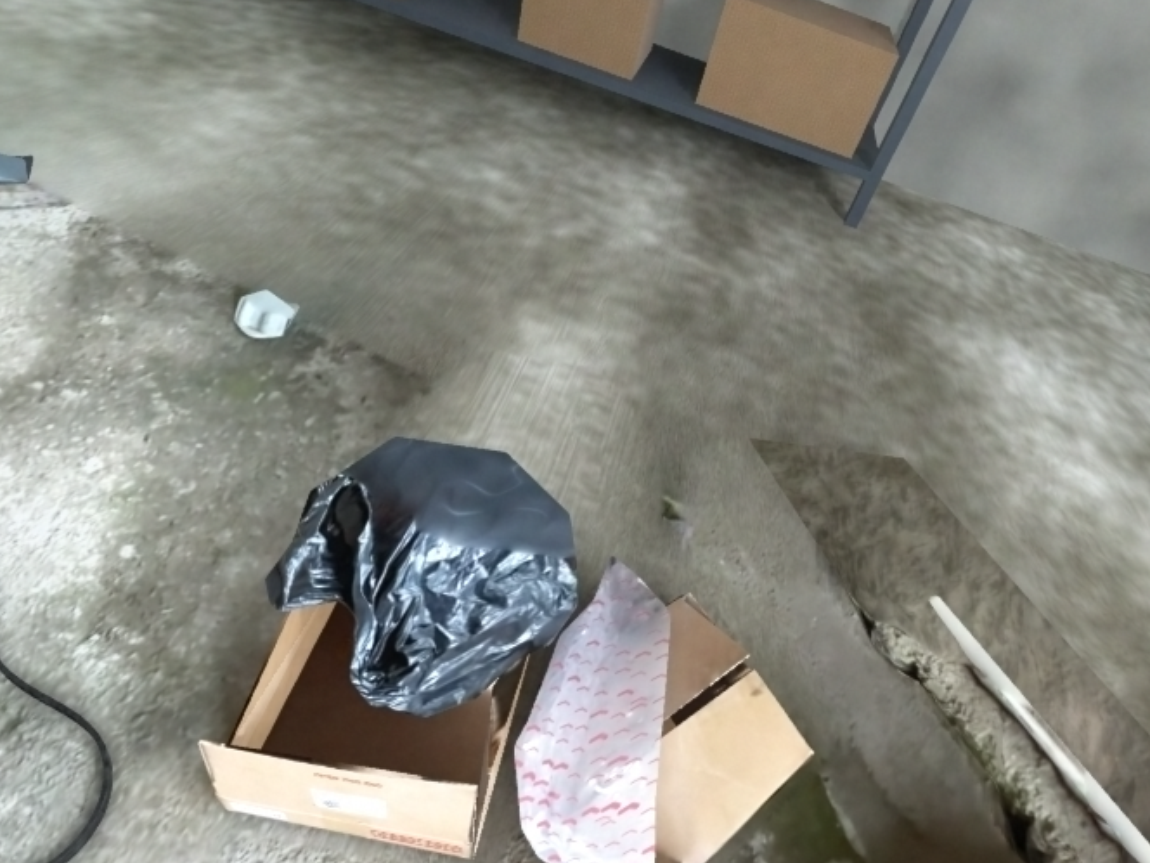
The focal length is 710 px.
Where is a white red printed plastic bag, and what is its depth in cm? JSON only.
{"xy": [586, 690], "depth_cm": 80.1}
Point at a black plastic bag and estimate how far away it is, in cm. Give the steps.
Position in the image: (385, 531)
Edges: (337, 474), (517, 658)
Size in pixels = √((517 - 337)² + (658 - 474)²) = 257 px
Real size ≈ 29.5 cm
Distance from the camera = focal length · real size / size in pixels = 710 · 29.5 / 257 = 81.5 cm
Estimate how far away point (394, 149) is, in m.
1.807
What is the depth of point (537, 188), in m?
1.874
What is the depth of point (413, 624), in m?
0.723
